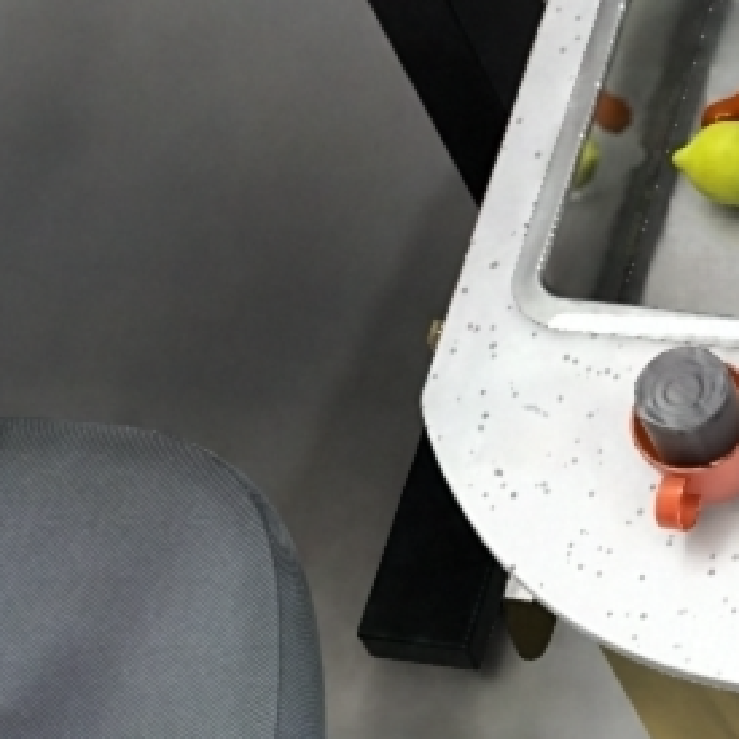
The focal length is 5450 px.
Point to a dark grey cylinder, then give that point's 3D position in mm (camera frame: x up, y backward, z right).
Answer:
(673, 393), at (-10, -2360, 132)

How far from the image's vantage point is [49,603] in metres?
2.600

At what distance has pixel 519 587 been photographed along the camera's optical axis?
2539 millimetres

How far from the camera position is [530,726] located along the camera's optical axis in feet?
9.931

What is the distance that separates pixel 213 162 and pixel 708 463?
967mm

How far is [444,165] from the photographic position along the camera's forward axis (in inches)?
127.70

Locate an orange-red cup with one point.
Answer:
(729, 476)

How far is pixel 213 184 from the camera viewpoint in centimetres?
328.6

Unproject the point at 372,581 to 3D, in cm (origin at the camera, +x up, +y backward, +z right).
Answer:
(-12.1, -310.7, 0.2)

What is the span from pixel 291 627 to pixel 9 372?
2.403ft

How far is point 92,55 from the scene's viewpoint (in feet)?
11.039

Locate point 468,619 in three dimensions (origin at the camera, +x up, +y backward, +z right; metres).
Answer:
(-0.139, -3.031, 0.055)

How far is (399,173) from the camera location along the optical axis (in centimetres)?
325.0

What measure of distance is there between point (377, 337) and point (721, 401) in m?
0.856

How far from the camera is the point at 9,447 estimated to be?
2.671 metres

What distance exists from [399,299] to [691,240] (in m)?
0.655
